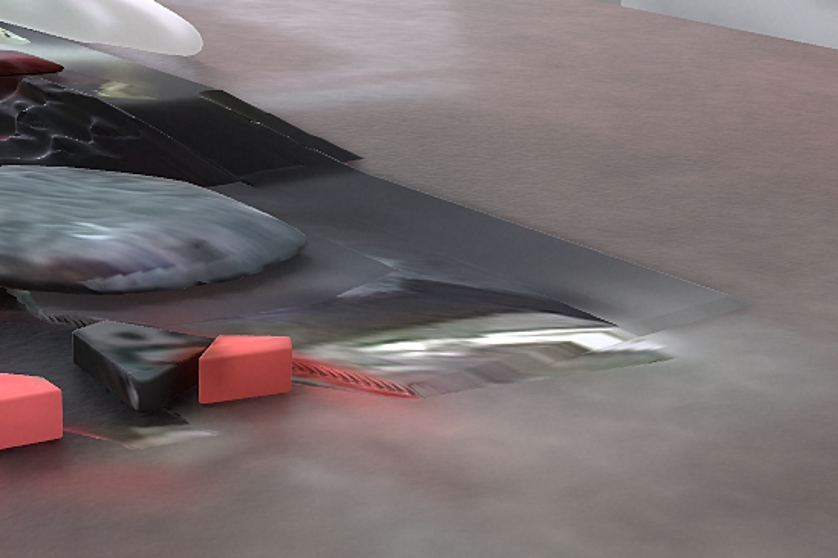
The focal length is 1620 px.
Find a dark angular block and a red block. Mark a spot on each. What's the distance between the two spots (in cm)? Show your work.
Dark angular block: pixel (110, 350), depth ≈ 53.7 cm
Red block: pixel (220, 366), depth ≈ 52.7 cm
Difference across the image ≈ 3.8 cm
Depth difference = 53.7 - 52.7 = 1.0 cm
Straight-line distance = sqrt(difference across the image^2 + depth difference^2) = sqrt(3.8^2 + 1.0^2) = 3.9 cm
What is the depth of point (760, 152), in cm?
93.9
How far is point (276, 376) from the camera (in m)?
0.54
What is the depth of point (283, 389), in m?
0.54
